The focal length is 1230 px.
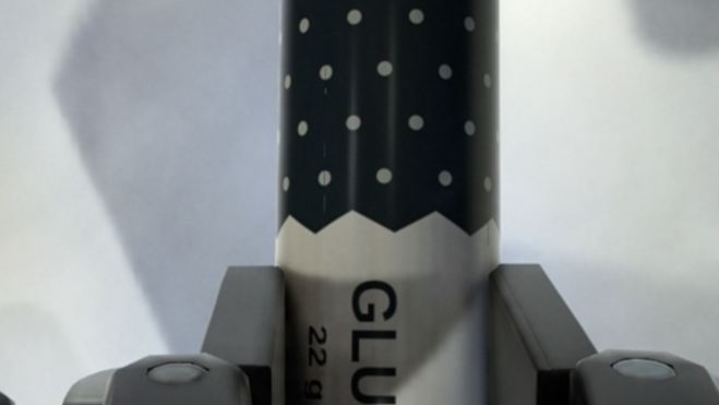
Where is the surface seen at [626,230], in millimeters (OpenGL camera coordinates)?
(62, -7, -288)

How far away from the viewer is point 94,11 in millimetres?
302

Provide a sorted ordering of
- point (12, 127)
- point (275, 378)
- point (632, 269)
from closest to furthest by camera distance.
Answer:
point (275, 378), point (632, 269), point (12, 127)

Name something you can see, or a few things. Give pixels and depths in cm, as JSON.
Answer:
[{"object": "glue stick", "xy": [384, 228], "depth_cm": 13.4}]

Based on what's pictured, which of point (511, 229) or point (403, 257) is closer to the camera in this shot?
point (403, 257)

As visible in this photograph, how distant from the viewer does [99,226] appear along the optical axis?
1.080 ft

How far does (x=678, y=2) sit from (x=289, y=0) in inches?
5.57

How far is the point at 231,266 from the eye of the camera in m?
0.142

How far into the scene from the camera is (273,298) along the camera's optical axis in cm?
13.1

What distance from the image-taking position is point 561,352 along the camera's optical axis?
114 millimetres

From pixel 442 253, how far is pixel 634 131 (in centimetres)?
15.3

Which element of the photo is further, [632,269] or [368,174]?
[632,269]

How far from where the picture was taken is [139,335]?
341mm

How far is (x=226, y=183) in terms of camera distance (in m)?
0.313

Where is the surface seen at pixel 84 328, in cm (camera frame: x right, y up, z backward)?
(-7.8, -3.5, -34.6)

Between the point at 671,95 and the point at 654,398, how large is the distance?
0.609 ft

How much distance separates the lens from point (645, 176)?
0.921 feet

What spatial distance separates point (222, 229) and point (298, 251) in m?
0.183
